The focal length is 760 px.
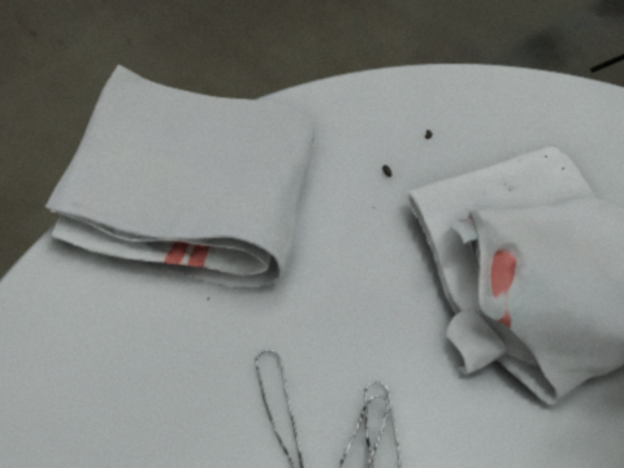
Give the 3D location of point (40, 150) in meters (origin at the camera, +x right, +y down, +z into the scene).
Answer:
(-0.511, -0.158, 1.435)

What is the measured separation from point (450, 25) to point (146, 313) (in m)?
1.47

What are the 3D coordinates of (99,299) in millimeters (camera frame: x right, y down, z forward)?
(-142, 44, 509)

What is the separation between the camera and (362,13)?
176.9cm

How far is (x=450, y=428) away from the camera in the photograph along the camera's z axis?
1.639 feet

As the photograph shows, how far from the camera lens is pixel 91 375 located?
0.48m

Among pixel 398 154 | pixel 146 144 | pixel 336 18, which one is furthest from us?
pixel 336 18

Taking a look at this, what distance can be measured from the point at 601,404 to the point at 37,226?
42.68 inches

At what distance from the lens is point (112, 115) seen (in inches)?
22.19

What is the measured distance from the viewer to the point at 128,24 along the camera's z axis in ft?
5.37

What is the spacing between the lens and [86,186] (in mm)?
521

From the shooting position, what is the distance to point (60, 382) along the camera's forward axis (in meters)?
0.48

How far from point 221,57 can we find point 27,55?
0.39 meters

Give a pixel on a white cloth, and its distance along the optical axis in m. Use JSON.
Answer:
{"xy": [553, 259], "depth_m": 0.511}

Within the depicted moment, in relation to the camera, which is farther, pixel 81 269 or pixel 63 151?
pixel 63 151

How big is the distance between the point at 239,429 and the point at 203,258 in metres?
0.12

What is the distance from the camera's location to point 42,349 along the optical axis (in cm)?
48.6

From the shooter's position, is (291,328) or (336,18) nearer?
(291,328)
